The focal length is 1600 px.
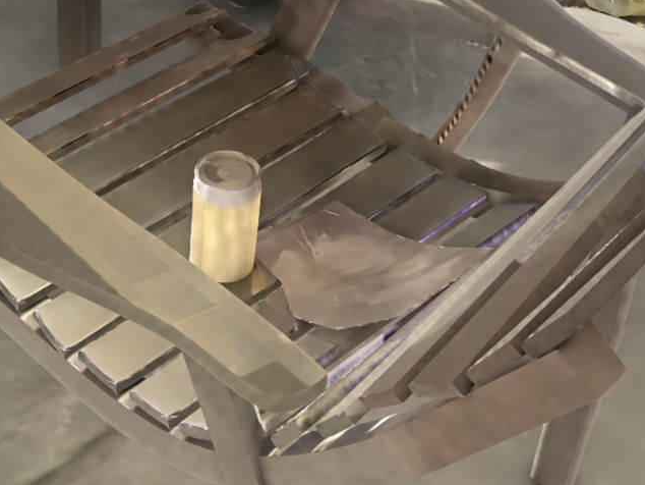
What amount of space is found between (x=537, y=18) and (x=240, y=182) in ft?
1.02

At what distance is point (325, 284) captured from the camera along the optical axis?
1388 mm

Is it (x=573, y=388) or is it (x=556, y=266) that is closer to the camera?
(x=573, y=388)

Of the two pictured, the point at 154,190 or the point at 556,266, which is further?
the point at 154,190

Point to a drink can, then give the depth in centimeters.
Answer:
(230,236), 136.3 centimeters

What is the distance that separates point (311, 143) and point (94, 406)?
36.2 centimetres

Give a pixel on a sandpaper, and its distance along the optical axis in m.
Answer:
(359, 276), 1.387 m

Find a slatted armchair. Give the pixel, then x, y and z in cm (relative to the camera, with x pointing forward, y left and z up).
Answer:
[502,341], at (97.5, -10.9, -6.0)

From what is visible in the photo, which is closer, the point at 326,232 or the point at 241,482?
the point at 241,482

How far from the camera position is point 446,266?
4.374 feet

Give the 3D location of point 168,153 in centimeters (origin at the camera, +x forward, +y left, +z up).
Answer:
(151.0, 14.5, 8.4)

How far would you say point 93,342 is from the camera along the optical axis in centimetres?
132.5

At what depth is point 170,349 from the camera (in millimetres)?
1332

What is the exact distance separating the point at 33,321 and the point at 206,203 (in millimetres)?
178

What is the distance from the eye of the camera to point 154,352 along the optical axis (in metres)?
1.33

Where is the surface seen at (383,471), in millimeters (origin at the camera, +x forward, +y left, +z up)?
(1086, -41, -155)

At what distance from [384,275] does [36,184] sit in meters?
0.33

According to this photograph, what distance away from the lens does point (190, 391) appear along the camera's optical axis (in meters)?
1.29

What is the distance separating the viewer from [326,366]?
1297 millimetres

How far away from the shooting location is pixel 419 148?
1.57m
